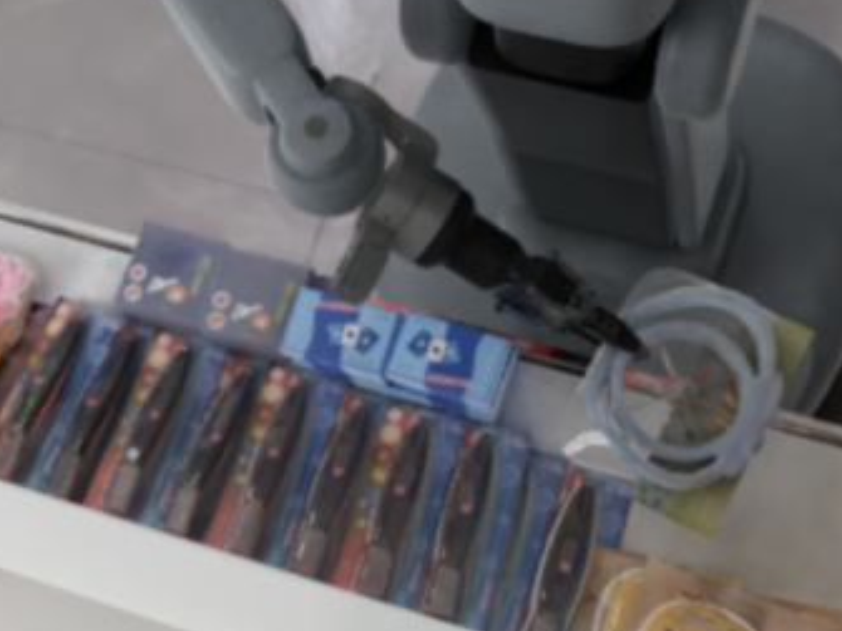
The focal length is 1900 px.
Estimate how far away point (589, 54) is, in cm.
149.5
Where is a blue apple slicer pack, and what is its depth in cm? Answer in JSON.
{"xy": [712, 413], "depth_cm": 148.1}
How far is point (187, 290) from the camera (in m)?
1.672
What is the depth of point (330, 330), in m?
1.613
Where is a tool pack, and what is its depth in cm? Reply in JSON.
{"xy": [242, 393], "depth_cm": 164.8}
